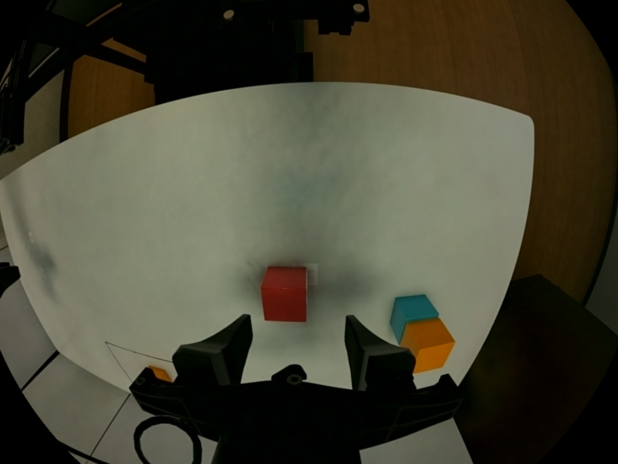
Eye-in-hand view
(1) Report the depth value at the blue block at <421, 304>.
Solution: Approx. 8.8 inches.
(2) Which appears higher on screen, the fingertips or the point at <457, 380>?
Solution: The fingertips.
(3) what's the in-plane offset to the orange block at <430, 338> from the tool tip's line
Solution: Right: 4.9 inches and down: 1.3 inches.
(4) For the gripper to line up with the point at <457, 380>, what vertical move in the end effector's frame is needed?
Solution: Down: 9.8 inches.
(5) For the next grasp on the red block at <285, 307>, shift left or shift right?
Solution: Left.
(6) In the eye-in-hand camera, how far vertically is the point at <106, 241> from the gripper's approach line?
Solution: Up: 1.6 inches.
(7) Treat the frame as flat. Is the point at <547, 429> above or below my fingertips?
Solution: Below.
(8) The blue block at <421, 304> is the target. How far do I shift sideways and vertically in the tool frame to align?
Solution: Right: 5.2 inches and down: 0.8 inches.
